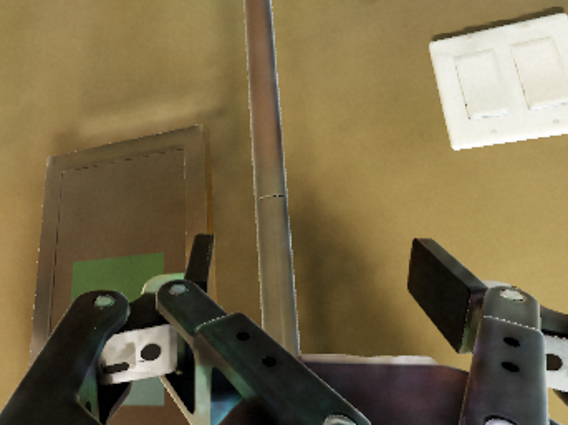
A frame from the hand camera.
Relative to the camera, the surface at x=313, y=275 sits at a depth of 16.7in.
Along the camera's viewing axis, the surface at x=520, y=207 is 15.6in out.
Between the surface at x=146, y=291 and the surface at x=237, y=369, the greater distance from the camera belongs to the surface at x=146, y=291.
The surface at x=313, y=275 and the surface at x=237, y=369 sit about 13.5in from each other.
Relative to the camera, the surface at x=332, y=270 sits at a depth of 16.6in.
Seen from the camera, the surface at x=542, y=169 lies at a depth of 15.7in.
